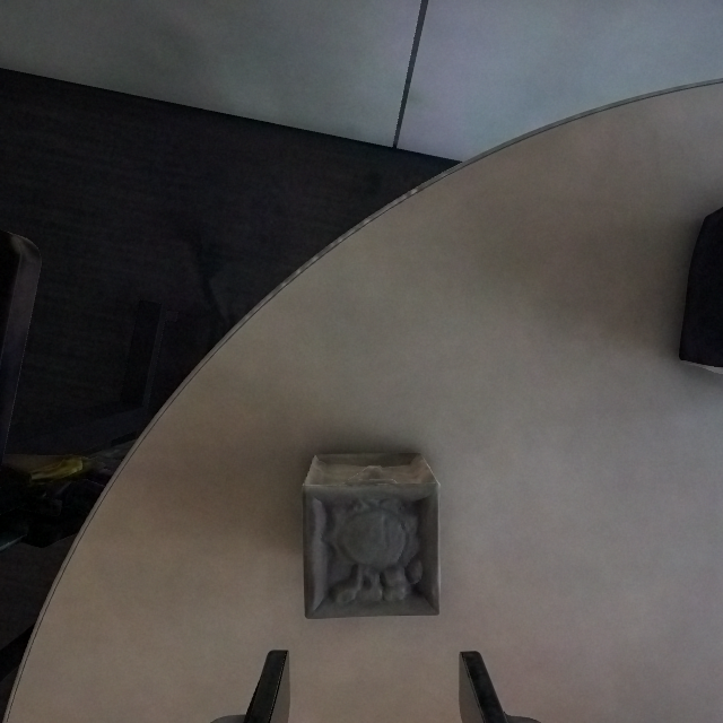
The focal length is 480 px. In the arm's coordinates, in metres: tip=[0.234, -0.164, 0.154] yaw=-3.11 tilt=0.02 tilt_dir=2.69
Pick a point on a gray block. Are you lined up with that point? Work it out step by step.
Gray block: pixel (366, 494)
Spot straight below the gripper: (365, 564)
Error right in the image ≈ -0.001 m
Error up in the image ≈ 0.053 m
Image right, in the arm's axes = (cos(yaw), sin(yaw)) = (cos(-3.11), sin(-3.11)) = (-1.000, -0.032)
Image up, in the arm's axes = (-sin(yaw), cos(yaw)) = (0.032, -1.000)
Move = error right × image right + error up × image up = -0.001 × (-1.000, -0.032) + 0.053 × (0.032, -1.000) = (0.003, -0.053) m
New position = tip + move = (0.234, -0.164) + (0.003, -0.053) = (0.237, -0.217) m
Length of the move = √(0.003² + (-0.053)²) = 0.053 m
Lined up (within 0.02 m)? 0.053 ≥ 0.02, so no
